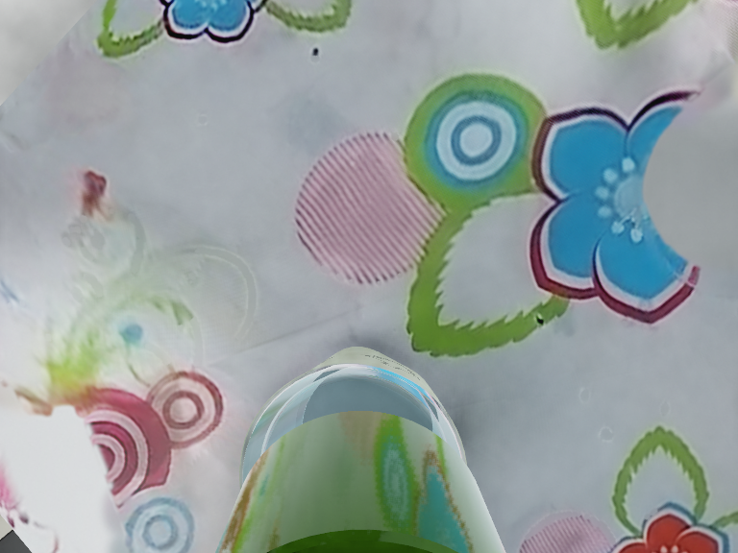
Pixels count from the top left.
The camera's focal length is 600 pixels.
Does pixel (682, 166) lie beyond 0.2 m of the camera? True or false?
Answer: True.
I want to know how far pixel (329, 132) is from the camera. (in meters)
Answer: 0.250 m.
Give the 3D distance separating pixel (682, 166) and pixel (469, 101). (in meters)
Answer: 0.089 m.
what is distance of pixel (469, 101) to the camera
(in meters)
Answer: 0.247 m.
